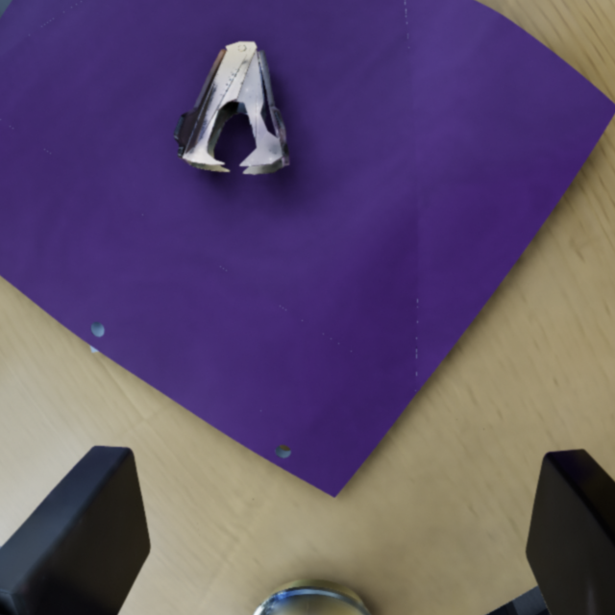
Along the camera's viewing axis, the purple folder near (374,105) is 20.8 cm out.
Along the camera's viewing axis, point (128,63) is 20.6 cm out.
Of point (594,422) and the staple remover near (192,131), the shallower in depth is the staple remover near (192,131).
The direct distance between the staple remover near (192,131) and the purple folder near (374,105) works out to 7.9 cm.
The distance between the lens and point (551,159) is 19.7 cm.
The estimated depth of point (200,13) from the camera is 20.2 cm.
